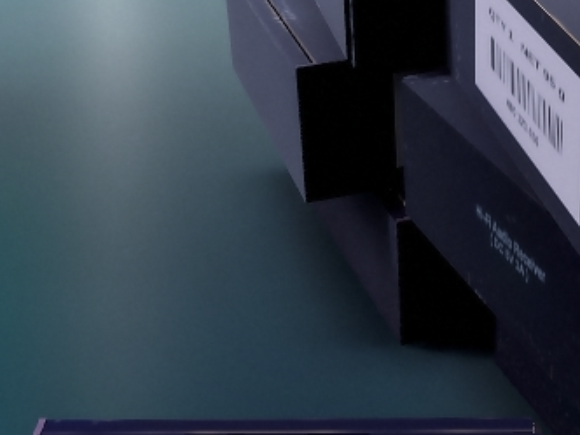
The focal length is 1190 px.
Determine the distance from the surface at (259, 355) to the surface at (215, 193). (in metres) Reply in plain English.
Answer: The distance of the surface at (259, 355) from the surface at (215, 193) is about 0.087 m.
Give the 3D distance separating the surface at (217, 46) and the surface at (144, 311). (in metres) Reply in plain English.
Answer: As the crow flies, the surface at (217, 46) to the surface at (144, 311) is 0.187 m.
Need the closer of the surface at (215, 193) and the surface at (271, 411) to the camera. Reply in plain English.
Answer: Depth-wise, of the surface at (215, 193) and the surface at (271, 411), the nearer is the surface at (271, 411).
